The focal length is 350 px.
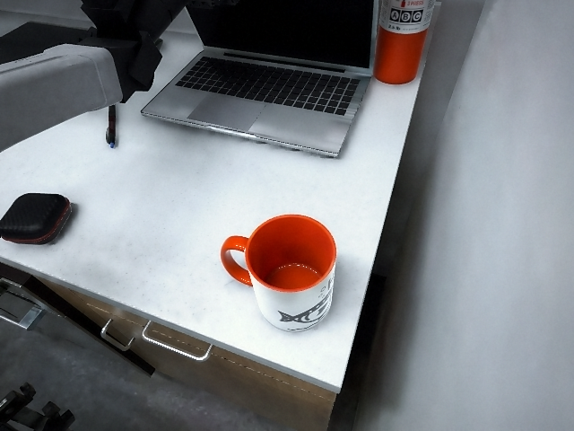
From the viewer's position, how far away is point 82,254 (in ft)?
1.45

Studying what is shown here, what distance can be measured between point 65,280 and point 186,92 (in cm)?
38.0

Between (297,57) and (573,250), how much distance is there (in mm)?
611

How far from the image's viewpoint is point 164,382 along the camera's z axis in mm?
1161

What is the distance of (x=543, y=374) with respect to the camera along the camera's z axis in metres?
0.14

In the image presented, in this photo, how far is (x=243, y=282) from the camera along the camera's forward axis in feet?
1.27

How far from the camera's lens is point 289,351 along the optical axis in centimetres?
35.2

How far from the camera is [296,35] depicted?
0.61 meters

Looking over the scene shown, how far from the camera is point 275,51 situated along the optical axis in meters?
0.66

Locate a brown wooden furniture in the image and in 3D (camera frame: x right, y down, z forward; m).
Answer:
[307, 417], at (0.040, 0.402, 0.691)

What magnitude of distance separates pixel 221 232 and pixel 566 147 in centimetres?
36.4

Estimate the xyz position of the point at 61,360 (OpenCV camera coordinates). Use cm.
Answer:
(-80.0, 51.3, 122.7)

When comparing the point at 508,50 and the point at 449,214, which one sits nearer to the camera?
the point at 508,50

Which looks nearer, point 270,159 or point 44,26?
point 270,159

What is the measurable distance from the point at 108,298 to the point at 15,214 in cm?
17.8

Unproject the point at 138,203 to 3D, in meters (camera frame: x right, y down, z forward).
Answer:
(-0.210, -0.017, 0.490)

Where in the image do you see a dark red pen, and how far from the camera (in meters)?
[112,118], 0.601 meters

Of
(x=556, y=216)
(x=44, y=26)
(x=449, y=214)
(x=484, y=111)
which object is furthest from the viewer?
(x=44, y=26)

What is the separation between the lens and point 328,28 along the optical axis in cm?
57.1
